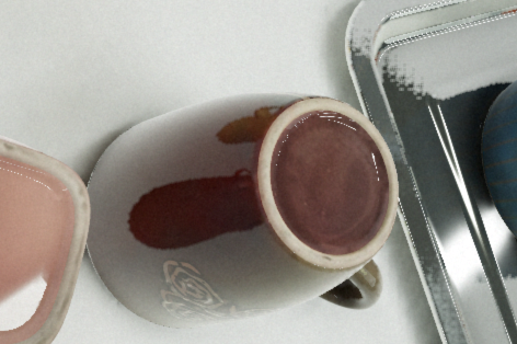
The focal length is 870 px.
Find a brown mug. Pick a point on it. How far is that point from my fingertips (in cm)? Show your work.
Where the fingertips would meet: at (299, 123), depth ≈ 10.7 cm
Brown mug: at (186, 195), depth ≈ 21.9 cm
Forward = object depth - fingertip depth = 21.9 - 10.7 = 11.2 cm
Right of the fingertips ≈ -2.2 cm
Down from the fingertips ≈ 2.8 cm
Distance = sqrt(forward^2 + right^2 + down^2) = sqrt(11.2^2 + (-2.2)^2 + 2.8^2) = 11.8 cm
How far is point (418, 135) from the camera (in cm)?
34.2
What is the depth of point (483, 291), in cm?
33.7
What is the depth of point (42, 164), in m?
0.18
